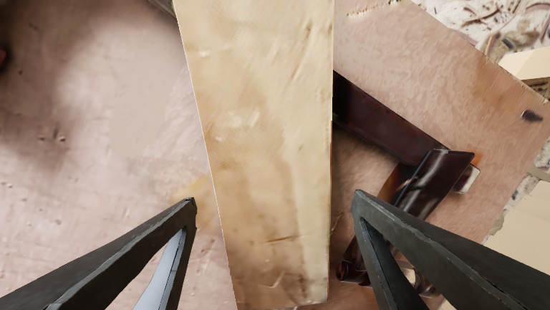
How much distance separates the camera from point x=290, y=30? In inches, please. Just the number.
2.6
How much distance separates the camera from point x=352, y=114? In inches, please. Just the number.
4.0
How much distance separates the camera from point x=185, y=35? In inches, please. Just the number.
2.5
How much distance separates the camera from the wooden block near x=280, y=235? In inches, please. Just the number.
3.8
How much distance separates the camera from point x=515, y=262? In inches, please. Just the number.
1.6
How much distance separates the camera from point x=312, y=173? In inches, please. Just the number.
3.4
